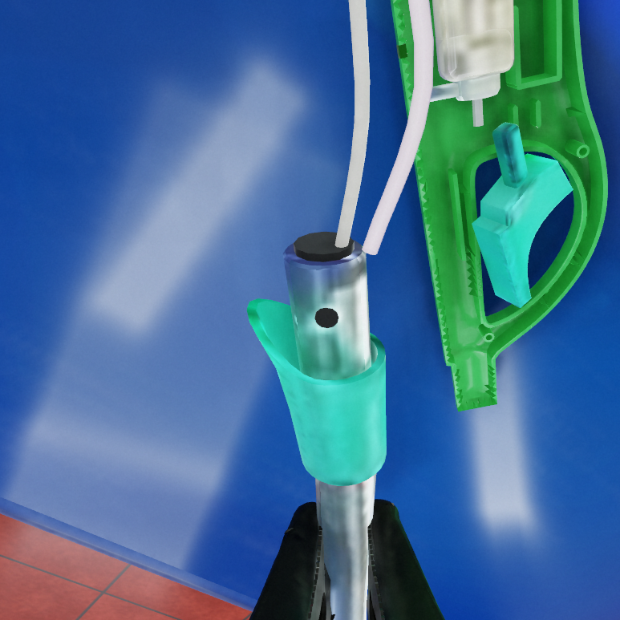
sideways and vertical correction to aim the gripper at the teal trigger? (in centimetres) Right 4 centimeters; up 5 centimeters
tcp to the teal trigger along the approach axis, how far
(in centimetres) 4 centimeters
